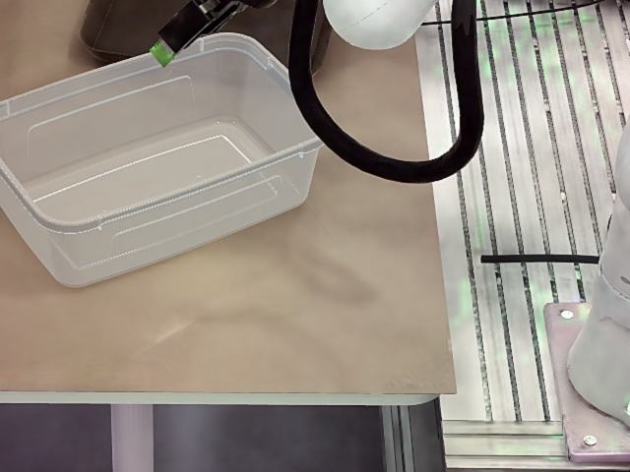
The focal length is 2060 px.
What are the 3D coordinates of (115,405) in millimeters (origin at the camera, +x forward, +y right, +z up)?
(2106, -204, -174)

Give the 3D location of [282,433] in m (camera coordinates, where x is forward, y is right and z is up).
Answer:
(3.110, -0.050, -0.298)

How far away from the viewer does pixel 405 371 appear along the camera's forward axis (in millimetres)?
1974

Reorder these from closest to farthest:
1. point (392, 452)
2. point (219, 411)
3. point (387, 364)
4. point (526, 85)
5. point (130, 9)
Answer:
point (387, 364) → point (130, 9) → point (526, 85) → point (392, 452) → point (219, 411)

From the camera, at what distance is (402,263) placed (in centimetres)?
208.9

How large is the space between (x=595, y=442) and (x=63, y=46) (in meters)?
0.754

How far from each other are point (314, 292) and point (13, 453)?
1.131 m

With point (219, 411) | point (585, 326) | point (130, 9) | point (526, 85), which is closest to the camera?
point (585, 326)

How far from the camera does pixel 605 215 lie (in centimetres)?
237.5

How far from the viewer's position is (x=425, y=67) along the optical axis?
2.571 m

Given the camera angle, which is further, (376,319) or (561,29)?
(561,29)

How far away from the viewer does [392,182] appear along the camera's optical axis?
7.165ft

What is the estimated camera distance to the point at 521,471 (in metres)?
2.085

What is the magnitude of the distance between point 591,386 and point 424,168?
1.104ft

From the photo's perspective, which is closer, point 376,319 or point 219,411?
point 376,319

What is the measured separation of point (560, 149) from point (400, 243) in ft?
1.379

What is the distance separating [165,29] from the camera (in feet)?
6.556

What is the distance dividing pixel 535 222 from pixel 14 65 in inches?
24.28

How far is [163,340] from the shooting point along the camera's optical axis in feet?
6.531

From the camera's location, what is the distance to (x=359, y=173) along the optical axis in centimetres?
219.2

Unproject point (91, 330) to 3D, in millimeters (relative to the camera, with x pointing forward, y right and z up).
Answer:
(1996, -217, -92)

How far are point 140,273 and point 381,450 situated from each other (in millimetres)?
1105

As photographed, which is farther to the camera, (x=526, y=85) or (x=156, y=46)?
(x=526, y=85)
